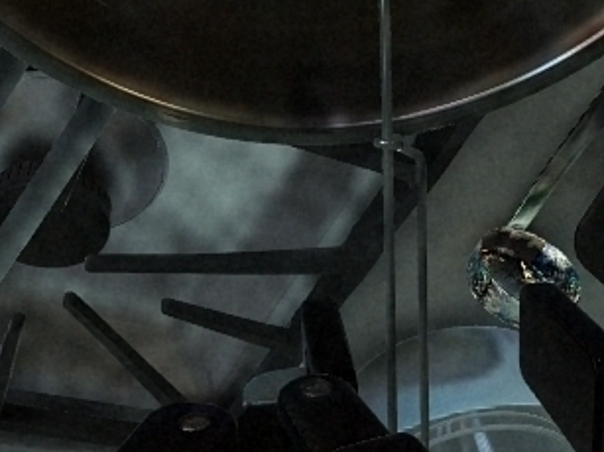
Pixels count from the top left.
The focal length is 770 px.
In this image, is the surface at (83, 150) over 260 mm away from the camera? No.
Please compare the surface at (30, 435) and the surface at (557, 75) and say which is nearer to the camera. The surface at (557, 75).
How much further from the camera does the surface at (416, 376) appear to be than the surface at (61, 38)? Around 295 mm.
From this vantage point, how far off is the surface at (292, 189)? Around 409 mm.
